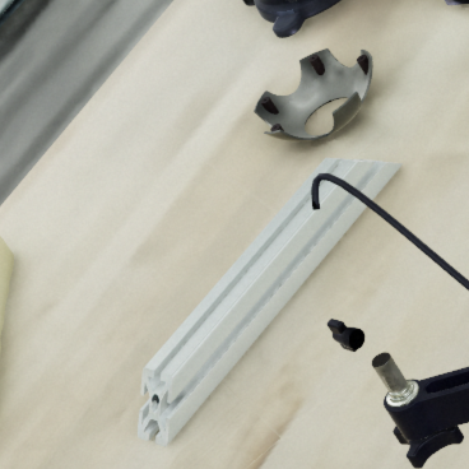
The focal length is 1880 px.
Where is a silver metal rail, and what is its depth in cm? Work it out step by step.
Pixel: (182, 380)
Opposite edges: (137, 427), (362, 159)
Size in the image = √((362 - 137)² + (427 - 159)²) = 350 px
Real size ≈ 27.1 cm
Depth = focal length × real size / size in the image = 1880 × 27.1 / 350 = 145.6 cm
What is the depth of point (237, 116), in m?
1.695
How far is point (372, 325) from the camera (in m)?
1.353
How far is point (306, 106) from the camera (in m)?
1.633
